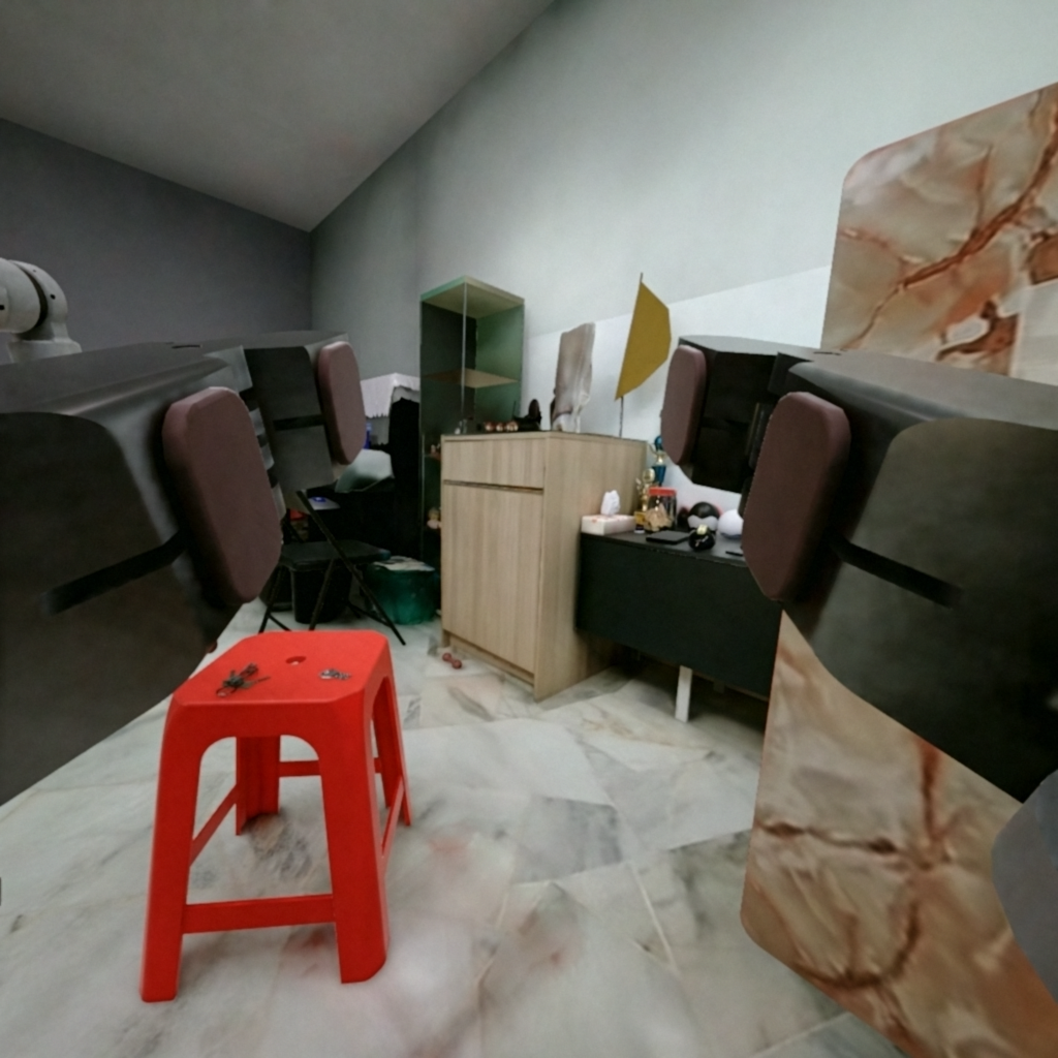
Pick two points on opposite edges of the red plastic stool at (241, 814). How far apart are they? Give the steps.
Physical size ≈ 36.7 cm
Edges: (155, 807), (395, 829)
Apparent size = sqrt((395 - 155)^2 + (829 - 807)^2) = 241 px
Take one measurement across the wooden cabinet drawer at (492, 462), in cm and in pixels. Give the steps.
Physical size ≈ 15.3 cm
Edges: (492, 483), (494, 440)
Apparent size = sqrt((494 - 492)^2 + (483 - 440)^2) = 43 px
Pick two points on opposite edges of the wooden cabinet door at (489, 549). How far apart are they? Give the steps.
Physical size ≈ 61.6 cm
Edges: (485, 648), (492, 486)
Apparent size = sqrt((492 - 485)^2 + (648 - 486)^2) = 162 px
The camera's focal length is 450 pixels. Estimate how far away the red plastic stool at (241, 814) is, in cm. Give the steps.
Depth = focal length * physical size / apparent size = 450 * 36.7 / 241 = 68.5 cm
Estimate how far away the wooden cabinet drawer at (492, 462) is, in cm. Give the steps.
Depth = focal length * physical size / apparent size = 450 * 15.3 / 43 = 160.1 cm
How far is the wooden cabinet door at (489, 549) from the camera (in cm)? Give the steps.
Depth = focal length * physical size / apparent size = 450 * 61.6 / 162 = 171.1 cm
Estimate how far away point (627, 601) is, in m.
1.442
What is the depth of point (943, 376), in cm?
6.3
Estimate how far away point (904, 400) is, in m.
0.050
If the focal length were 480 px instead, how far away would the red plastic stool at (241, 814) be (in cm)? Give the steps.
Depth = focal length * physical size / apparent size = 480 * 36.7 / 241 = 73.1 cm
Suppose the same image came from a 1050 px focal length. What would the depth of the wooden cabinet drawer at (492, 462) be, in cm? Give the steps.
Depth = focal length * physical size / apparent size = 1050 * 15.3 / 43 = 373.6 cm
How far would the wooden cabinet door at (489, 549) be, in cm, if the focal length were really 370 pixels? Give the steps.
Depth = focal length * physical size / apparent size = 370 * 61.6 / 162 = 140.7 cm
